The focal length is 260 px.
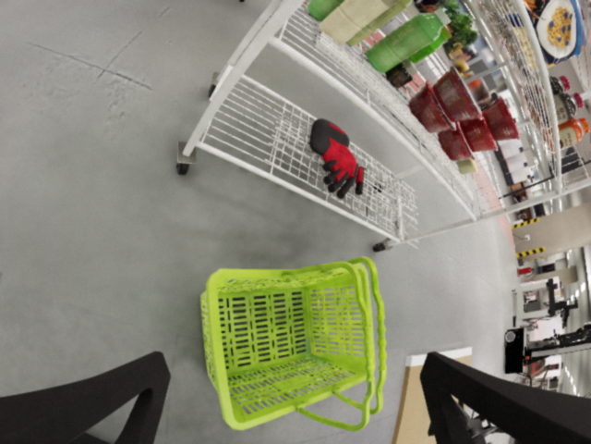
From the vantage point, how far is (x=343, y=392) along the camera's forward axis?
64.8 cm

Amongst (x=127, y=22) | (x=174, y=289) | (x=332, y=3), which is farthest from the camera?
(x=127, y=22)

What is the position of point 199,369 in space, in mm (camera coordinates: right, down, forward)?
(-198, 302, 448)

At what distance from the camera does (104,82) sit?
447 millimetres

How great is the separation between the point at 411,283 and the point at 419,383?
17.55 inches

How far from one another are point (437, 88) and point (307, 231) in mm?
488

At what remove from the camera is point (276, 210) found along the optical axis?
67.2 cm

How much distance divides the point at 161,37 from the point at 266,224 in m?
0.651

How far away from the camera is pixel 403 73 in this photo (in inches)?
16.42

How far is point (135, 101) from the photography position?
0.493m

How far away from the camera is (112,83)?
459 millimetres

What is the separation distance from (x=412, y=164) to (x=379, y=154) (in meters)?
0.351

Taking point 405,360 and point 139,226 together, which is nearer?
point 139,226

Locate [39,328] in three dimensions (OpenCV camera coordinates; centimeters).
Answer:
(-46.3, 19.3, 27.5)

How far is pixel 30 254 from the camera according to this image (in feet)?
0.976

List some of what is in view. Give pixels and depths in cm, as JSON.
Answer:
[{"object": "green basket", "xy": [350, 363], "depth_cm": 52.6}, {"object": "green container", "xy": [419, 30], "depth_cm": 32.3}, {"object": "price rail", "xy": [415, 125], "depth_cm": 43.5}, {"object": "white wire rack", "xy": [247, 59], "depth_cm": 28.2}, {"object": "dark cylinder", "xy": [404, 74], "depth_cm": 41.7}]

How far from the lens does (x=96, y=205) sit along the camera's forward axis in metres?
0.405

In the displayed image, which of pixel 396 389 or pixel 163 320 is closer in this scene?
pixel 163 320
